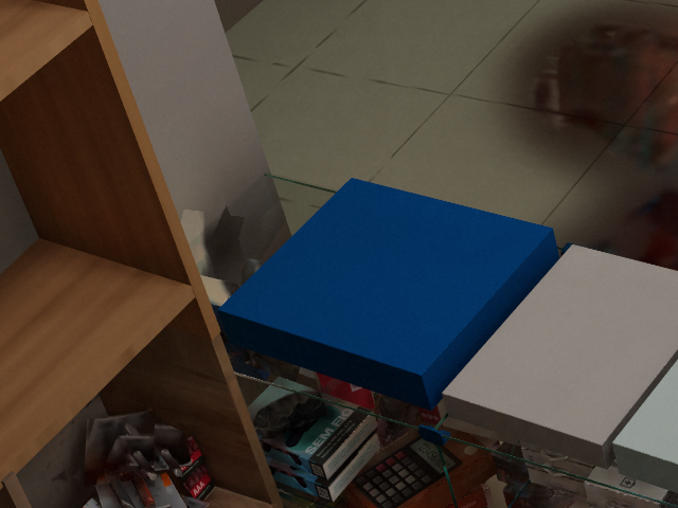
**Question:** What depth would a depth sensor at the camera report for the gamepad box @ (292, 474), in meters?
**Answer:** 2.33 metres.

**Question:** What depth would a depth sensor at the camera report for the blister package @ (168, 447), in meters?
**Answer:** 2.31 metres.

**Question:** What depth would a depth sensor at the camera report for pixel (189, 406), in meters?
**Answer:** 2.29 metres.

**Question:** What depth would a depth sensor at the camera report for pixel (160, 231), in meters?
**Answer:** 2.07 metres.

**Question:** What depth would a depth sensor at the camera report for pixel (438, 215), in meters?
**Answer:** 2.27 metres.

